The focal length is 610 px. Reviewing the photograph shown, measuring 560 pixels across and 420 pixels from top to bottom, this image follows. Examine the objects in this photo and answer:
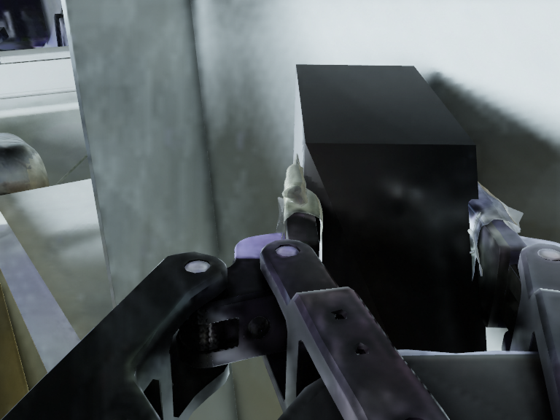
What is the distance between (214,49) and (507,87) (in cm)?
22.9

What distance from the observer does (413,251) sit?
152mm

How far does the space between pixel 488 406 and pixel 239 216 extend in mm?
329

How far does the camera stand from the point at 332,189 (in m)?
0.155

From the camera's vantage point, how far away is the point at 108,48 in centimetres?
38.6

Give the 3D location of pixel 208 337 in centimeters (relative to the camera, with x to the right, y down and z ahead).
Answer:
(-1.4, 2.5, 12.2)

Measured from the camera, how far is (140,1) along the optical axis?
390 millimetres

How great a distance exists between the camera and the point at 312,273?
0.118m

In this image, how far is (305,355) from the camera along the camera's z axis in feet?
0.343

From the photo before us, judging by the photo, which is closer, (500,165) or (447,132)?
(447,132)

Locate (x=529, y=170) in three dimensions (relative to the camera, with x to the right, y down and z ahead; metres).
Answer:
(0.083, -0.013, 0.204)

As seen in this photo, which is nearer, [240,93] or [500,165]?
[500,165]

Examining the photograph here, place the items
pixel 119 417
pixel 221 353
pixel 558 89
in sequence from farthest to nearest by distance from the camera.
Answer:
pixel 558 89, pixel 221 353, pixel 119 417

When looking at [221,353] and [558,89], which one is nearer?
[221,353]

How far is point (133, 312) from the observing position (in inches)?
4.19

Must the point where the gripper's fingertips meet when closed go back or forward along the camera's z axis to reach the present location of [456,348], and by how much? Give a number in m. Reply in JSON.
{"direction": "back", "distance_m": 0.027}

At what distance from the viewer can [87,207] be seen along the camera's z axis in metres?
0.848

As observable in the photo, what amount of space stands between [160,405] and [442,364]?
4.8 cm

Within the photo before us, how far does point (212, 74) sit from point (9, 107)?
4.280 ft

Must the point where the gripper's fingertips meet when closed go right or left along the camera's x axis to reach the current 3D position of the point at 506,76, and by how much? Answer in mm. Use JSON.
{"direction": "right", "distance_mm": 47}

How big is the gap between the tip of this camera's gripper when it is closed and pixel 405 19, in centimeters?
10.3

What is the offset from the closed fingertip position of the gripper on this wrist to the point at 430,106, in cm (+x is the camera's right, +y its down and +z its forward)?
(1.7, -3.4, 1.1)

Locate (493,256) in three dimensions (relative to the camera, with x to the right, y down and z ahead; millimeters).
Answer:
(49, 11, 140)

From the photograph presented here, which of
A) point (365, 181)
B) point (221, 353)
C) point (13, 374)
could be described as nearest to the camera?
point (221, 353)

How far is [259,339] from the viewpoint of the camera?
126mm

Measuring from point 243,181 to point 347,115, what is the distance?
0.732ft

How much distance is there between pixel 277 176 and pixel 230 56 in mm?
83
